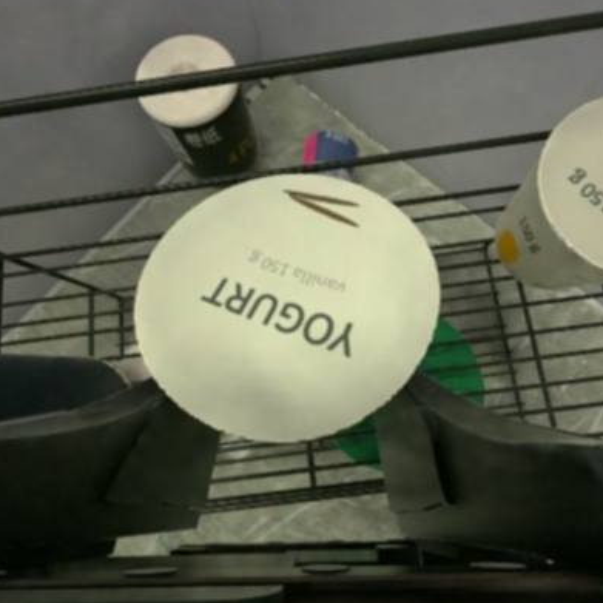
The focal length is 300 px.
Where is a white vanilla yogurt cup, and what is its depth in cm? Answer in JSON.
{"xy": [313, 320], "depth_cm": 8.9}
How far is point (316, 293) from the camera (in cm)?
9.2
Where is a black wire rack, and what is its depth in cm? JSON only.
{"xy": [395, 51], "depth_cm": 10.7}
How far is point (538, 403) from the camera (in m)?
0.321
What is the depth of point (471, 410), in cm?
7.4
